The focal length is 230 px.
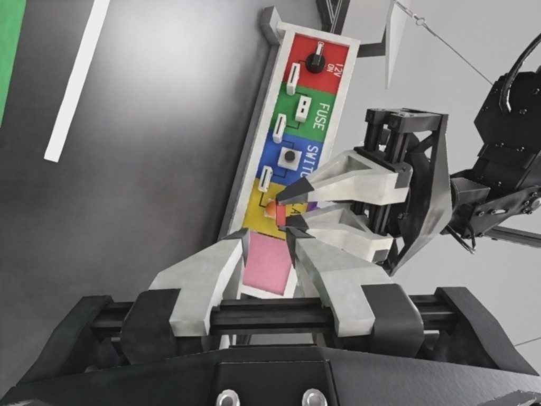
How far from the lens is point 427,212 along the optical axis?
0.551 ft

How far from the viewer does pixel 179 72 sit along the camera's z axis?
0.258 meters

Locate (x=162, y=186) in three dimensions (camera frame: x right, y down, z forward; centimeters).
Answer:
(-12.9, -2.0, 27.2)

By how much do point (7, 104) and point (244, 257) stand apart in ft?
0.632

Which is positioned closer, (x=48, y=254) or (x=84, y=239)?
(x=48, y=254)

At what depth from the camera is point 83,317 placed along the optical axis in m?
0.080

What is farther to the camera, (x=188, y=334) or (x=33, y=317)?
(x=33, y=317)

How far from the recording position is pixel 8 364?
184 mm

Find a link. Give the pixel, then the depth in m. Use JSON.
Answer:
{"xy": [294, 80], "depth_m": 0.336}

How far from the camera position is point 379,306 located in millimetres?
72

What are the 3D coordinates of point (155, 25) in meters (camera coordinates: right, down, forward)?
(-0.115, -0.176, 0.225)

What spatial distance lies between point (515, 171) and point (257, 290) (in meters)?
0.317

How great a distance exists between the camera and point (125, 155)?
0.227 metres

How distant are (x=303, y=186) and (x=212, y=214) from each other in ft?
0.717

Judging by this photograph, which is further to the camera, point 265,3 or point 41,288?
point 265,3

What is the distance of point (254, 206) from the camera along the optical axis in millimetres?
353

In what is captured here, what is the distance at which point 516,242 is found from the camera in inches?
13.86

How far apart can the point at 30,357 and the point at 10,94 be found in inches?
8.44

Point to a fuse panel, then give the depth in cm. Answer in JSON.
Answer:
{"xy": [316, 104], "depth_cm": 35.8}

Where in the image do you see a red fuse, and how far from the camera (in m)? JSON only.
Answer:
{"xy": [281, 210], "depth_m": 0.178}
